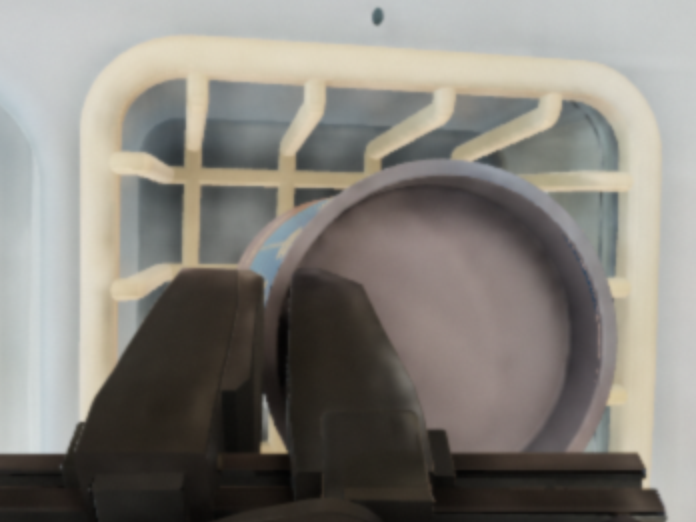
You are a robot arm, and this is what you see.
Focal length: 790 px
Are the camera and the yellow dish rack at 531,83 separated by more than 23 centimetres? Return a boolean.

false

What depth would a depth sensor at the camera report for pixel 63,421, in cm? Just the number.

16.8

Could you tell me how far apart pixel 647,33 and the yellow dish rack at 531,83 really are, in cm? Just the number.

3.8

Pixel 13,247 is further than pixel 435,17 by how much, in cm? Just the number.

3.2

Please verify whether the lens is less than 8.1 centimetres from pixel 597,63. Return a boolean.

false

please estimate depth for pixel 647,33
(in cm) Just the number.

19.6

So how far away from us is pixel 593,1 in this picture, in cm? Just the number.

19.3

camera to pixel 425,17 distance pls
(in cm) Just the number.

18.3

